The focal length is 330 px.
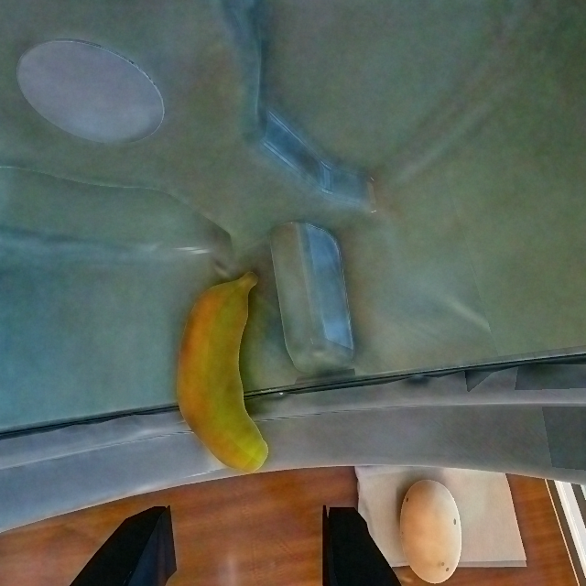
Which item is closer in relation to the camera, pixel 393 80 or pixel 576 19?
pixel 576 19

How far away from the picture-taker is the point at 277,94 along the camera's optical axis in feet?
0.33

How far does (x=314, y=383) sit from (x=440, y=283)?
0.242 feet

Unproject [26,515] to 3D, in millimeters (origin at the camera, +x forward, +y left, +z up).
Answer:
(143, 116, -97)

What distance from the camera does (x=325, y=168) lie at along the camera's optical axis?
13.3 centimetres

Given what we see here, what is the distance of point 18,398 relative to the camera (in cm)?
13.9

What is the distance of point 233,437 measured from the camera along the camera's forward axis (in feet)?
0.46

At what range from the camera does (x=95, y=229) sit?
158 mm

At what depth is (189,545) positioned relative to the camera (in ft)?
0.78

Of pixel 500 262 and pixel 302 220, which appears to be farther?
pixel 302 220

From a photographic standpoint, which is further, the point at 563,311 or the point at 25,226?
the point at 25,226

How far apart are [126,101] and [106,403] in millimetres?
134

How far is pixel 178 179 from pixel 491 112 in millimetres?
101

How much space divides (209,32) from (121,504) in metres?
0.29

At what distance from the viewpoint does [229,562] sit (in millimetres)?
235

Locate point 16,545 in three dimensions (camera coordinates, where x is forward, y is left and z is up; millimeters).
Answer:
(233, 196, -178)

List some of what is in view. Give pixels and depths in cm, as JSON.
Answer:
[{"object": "yellow banana", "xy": [217, 327], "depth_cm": 14.8}, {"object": "light brown potato", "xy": [442, 542], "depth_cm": 21.1}]

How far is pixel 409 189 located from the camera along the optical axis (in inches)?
5.35
